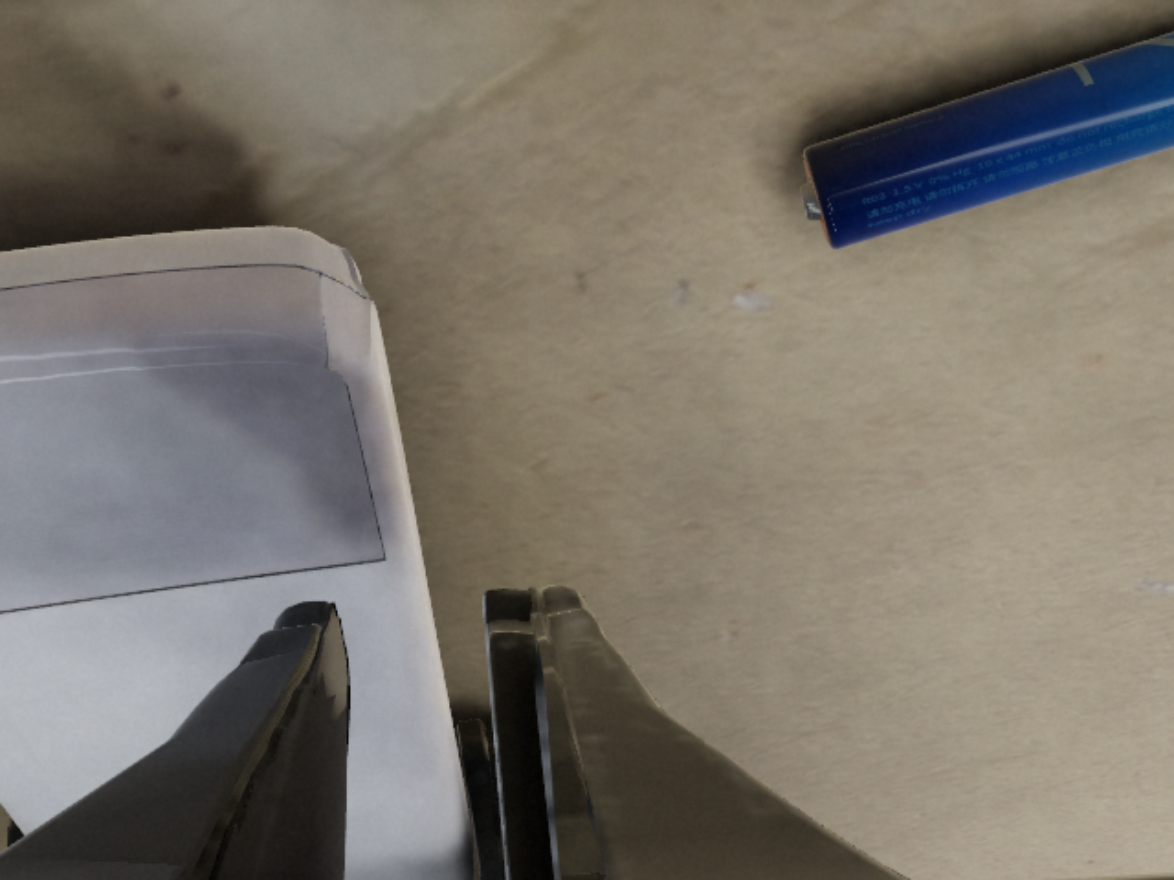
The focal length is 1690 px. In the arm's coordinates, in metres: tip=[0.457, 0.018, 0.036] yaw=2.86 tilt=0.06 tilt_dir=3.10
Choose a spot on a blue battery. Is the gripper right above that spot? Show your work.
Blue battery: pixel (1068, 134)
Where the gripper would land: (382, 263)
Gap right in the picture: about 0.065 m
Gap up in the picture: about 0.016 m
Picture right, in the arm's axes = (cos(yaw), sin(yaw)) = (cos(2.86), sin(2.86)) = (-0.961, 0.278)
Picture up, in the arm's axes = (-sin(yaw), cos(yaw)) = (-0.278, -0.961)
Move = gap right * picture right + gap up * picture up = 0.065 * (-0.961, 0.278) + 0.016 * (-0.278, -0.961) = (-0.067, 0.003) m
New position = tip + move = (0.457, 0.018) + (-0.067, 0.003) = (0.390, 0.021) m
Length of the move = sqrt((-0.067)^2 + 0.003^2) = 0.067 m
Lined up (within 0.02 m)? 0.067 >= 0.02, so no
